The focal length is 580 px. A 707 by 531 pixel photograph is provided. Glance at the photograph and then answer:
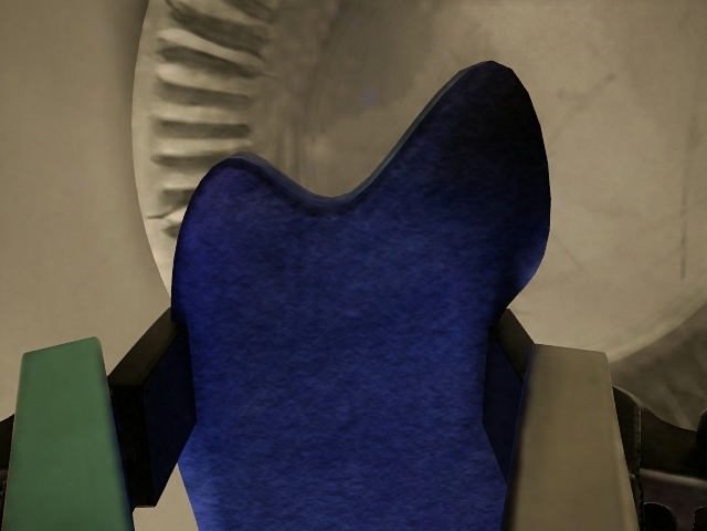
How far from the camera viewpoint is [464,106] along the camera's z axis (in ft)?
0.332

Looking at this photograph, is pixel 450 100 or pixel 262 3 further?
pixel 262 3

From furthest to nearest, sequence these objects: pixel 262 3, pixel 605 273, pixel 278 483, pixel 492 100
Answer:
pixel 605 273, pixel 262 3, pixel 278 483, pixel 492 100

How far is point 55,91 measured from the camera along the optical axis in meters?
0.164

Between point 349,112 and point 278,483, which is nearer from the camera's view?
point 278,483

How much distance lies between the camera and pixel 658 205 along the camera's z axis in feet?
0.561

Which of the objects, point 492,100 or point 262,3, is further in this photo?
point 262,3

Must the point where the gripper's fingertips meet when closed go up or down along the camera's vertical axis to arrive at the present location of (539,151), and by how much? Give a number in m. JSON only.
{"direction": "up", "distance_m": 0.038}

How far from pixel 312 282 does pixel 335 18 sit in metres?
0.084

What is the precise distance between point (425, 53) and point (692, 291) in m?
0.108

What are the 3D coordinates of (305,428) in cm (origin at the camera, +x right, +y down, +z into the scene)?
(-1.0, 3.4, 12.0)

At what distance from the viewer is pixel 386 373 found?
0.382 ft

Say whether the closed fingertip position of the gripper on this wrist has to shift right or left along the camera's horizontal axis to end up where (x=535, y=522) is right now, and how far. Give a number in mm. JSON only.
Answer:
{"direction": "right", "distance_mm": 18}

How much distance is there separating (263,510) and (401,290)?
58 millimetres

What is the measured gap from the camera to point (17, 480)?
5.3cm

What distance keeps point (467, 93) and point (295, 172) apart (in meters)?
0.078

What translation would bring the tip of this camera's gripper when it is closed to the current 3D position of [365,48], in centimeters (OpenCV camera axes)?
(0.6, -7.6, 2.6)

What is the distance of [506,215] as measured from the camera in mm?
107

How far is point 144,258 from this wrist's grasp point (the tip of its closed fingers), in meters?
0.078

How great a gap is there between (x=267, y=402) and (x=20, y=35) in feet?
0.406

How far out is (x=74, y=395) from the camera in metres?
0.067

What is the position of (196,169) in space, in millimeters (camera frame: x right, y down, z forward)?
(-41, -25, 154)

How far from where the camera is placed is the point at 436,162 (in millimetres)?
104

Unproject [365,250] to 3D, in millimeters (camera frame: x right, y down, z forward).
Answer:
(2, -3, 109)

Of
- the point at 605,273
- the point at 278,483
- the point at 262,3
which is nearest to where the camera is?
the point at 278,483

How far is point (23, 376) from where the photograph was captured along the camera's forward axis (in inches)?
2.84

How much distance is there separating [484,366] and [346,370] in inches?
1.08
